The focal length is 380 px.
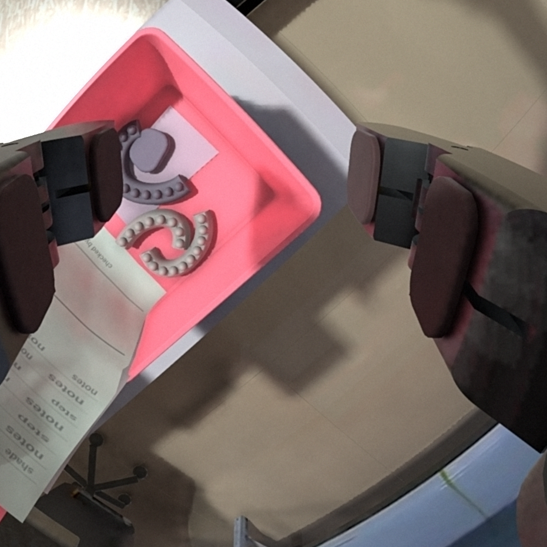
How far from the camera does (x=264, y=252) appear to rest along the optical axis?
0.226 m

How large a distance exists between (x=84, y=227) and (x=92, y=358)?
147 mm

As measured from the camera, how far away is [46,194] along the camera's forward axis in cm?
8.8

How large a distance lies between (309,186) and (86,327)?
17.2 cm

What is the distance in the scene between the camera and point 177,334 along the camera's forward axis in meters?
0.234

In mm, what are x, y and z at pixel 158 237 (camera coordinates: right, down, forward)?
(-88, -27, 284)

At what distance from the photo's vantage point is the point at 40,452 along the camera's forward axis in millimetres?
164

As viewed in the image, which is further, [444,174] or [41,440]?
[41,440]

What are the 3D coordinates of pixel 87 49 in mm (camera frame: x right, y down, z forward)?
(-195, -242, 328)

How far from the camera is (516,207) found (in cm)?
4.8

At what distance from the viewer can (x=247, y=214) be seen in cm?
28.3

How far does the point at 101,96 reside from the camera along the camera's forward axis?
205mm

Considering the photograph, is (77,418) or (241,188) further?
(241,188)

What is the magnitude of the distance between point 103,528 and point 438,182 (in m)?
1.332

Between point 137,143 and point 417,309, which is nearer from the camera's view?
point 417,309

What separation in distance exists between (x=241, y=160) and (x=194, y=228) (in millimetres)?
62

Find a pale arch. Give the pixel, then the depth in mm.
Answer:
(202, 220), 267 mm

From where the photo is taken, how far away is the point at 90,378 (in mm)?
212
